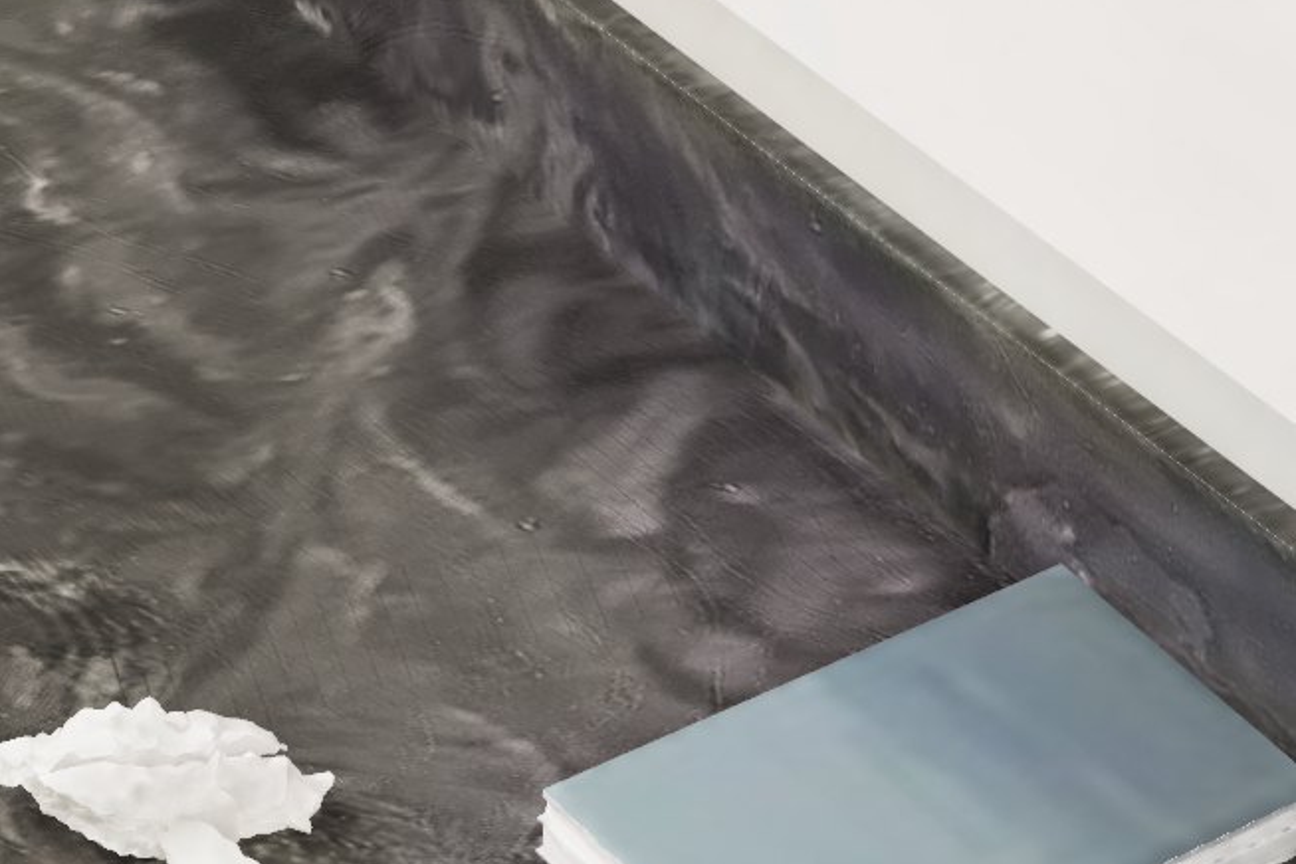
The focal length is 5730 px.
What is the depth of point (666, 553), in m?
2.12
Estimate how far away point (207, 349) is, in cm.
222.0
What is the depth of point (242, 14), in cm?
240.8
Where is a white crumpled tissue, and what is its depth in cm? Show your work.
Position in the image: (161, 777)
Edge pixels: (119, 855), (208, 713)
Size in the image = √((208 - 119)² + (855 - 713)²) = 168 px
True size ≈ 6.1 cm
Depth = focal length × true size / size in the image = 5730 × 6.1 / 168 = 208.1 cm
